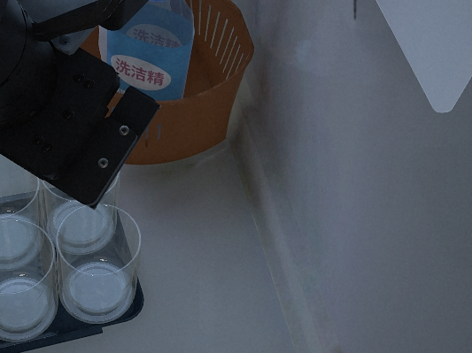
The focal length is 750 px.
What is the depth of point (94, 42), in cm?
81.0
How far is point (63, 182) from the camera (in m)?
0.389
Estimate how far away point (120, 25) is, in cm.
40.2
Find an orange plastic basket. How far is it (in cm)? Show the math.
Location: (194, 119)
Edge pixels: (170, 161), (235, 5)
Span in the image = √((235 − 170)² + (161 − 5)²) = 169 px
True span ≈ 17.6 cm
Depth = focal length × true span ÷ span in the image = 750 × 17.6 ÷ 169 = 78.1 cm
